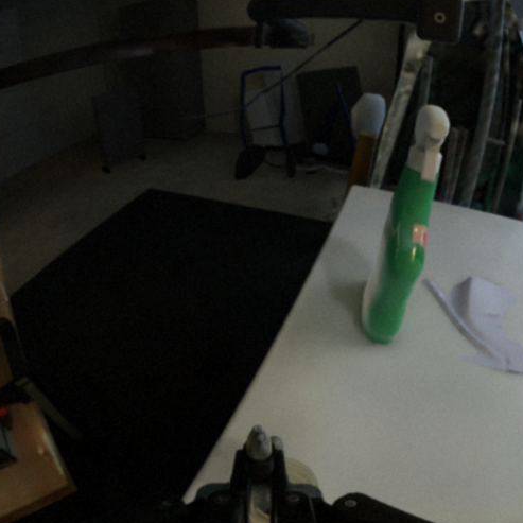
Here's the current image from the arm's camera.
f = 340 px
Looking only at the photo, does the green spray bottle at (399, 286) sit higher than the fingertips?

Yes.

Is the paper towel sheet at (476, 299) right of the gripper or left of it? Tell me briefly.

My answer: right.

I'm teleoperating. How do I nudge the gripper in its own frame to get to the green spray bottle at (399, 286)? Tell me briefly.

Go 13.8 cm right, 7.8 cm up and 17.9 cm forward.

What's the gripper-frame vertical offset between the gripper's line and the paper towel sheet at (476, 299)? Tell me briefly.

You need 5.1 cm up.

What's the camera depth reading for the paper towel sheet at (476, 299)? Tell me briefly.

Approximately 38.9 cm.

